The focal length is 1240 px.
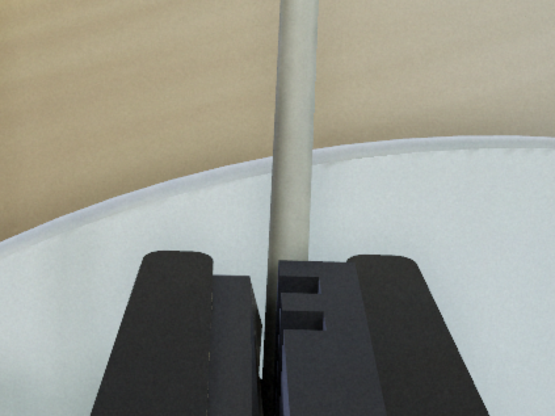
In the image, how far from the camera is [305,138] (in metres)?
0.065

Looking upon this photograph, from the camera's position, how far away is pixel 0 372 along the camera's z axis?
99mm

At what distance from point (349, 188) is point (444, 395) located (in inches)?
1.89

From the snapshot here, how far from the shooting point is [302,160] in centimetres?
6.5

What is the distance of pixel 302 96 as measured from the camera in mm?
64

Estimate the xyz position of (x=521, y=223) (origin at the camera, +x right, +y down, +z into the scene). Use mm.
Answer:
(20, 1, 102)

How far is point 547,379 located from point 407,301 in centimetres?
4.6

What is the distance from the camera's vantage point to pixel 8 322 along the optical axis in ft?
0.324

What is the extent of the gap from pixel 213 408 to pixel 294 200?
1.6cm

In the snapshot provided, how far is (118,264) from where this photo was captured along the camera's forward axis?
0.099 metres

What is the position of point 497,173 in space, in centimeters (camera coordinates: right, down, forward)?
(1.8, -0.3, 10.2)

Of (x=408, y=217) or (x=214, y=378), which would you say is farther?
(x=408, y=217)

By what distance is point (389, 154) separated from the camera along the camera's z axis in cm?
10.1

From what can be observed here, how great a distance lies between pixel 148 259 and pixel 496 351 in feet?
0.151

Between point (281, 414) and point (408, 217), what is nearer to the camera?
point (281, 414)

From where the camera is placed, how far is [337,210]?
10.1 centimetres

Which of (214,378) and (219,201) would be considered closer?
(214,378)

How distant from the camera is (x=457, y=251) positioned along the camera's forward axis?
0.102m

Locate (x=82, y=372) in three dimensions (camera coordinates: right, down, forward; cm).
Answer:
(-1.6, 1.3, 10.0)
